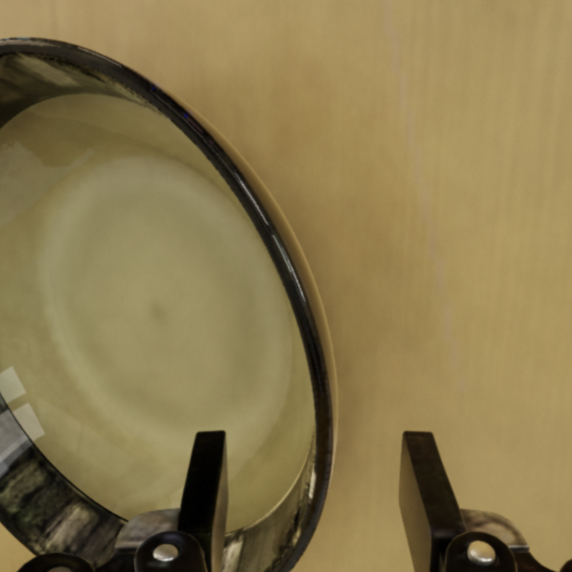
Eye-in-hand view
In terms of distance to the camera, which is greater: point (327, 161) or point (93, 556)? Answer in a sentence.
It would be point (93, 556).

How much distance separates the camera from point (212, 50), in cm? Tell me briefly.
Approximately 23.8 cm.

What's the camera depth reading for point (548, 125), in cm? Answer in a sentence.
Point (548, 125) sits about 19.2 cm away.

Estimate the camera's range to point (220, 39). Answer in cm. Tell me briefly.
23.5 cm from the camera.

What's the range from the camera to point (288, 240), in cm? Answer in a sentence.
I'd estimate 17.9 cm.

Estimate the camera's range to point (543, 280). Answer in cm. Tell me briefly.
Roughly 20.5 cm.

